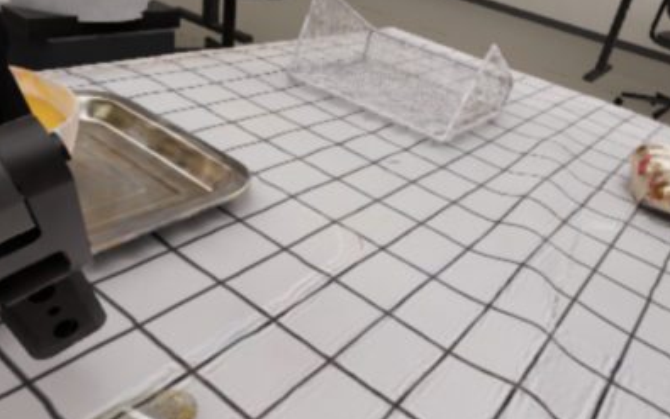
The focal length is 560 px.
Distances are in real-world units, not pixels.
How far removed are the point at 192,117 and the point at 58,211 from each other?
38.3 centimetres

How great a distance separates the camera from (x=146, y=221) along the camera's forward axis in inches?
12.00

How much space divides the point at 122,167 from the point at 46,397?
188mm

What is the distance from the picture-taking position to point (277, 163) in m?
0.421

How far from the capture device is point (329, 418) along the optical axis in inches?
9.09

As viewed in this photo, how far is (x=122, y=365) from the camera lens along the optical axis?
0.797ft

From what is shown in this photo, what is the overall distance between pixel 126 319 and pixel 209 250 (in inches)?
2.58

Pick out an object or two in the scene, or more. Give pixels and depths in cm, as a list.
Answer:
- wire mesh holder (357,70): 63.8 cm

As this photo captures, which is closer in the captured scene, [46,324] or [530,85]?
[46,324]

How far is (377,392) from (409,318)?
0.184ft

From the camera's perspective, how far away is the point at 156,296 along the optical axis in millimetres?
282

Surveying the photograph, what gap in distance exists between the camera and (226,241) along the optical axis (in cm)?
32.8

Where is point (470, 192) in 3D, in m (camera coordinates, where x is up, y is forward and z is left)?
(0.013, 0.431, -0.108)

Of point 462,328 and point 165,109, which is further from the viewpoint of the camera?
point 165,109

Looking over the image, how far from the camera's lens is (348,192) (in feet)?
1.315

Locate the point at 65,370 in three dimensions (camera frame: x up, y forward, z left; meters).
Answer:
(-0.066, 0.238, 0.109)

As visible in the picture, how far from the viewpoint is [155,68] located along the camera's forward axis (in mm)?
551

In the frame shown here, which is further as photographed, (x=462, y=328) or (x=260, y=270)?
(x=260, y=270)
